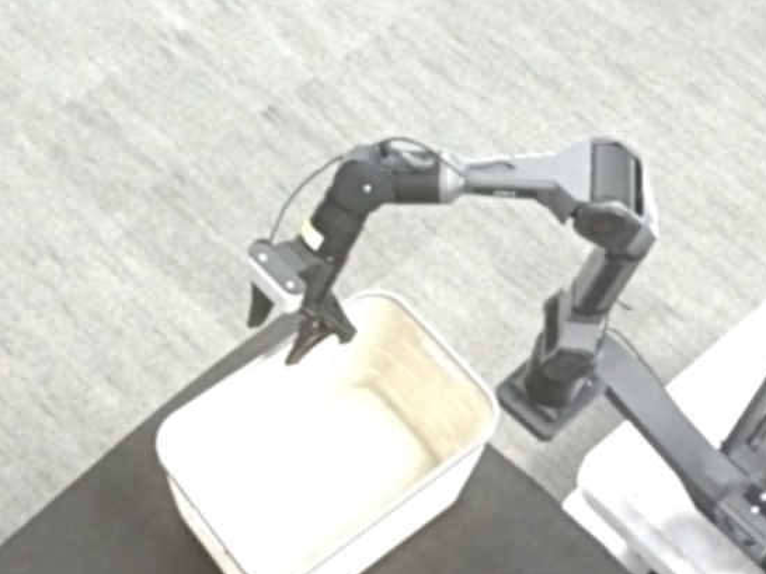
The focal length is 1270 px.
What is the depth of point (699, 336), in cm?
267.0
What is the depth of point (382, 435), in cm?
165.6
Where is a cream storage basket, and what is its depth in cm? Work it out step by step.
Location: (250, 444)
Edges: (201, 541), (454, 352)
Span in the image = sqrt((454 - 201)^2 + (541 - 352)^2) = 316 px
Physical span ≈ 36.9 cm
Depth = focal length * physical span / span in the image = 1270 * 36.9 / 316 = 148.3 cm
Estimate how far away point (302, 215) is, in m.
2.737
